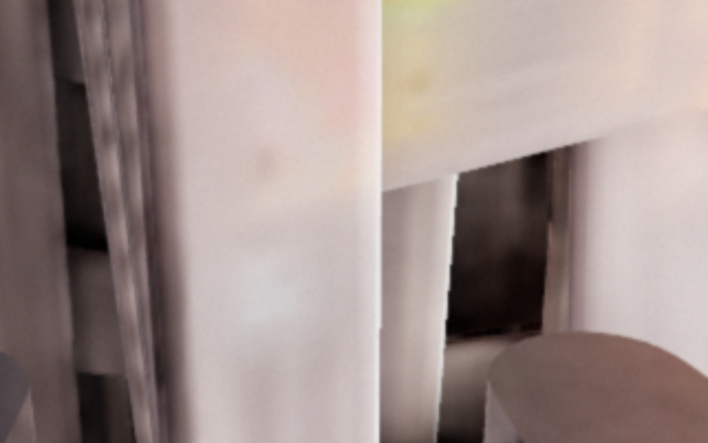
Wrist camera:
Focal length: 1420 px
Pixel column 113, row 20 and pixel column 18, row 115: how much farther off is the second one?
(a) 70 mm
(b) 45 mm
a
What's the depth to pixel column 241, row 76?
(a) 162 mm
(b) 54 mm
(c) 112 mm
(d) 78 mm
a
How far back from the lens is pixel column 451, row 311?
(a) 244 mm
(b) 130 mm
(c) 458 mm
a
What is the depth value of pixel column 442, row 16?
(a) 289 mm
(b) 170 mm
b
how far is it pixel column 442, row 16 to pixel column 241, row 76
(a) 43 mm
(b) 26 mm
b
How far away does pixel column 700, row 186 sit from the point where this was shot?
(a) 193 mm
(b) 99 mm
a
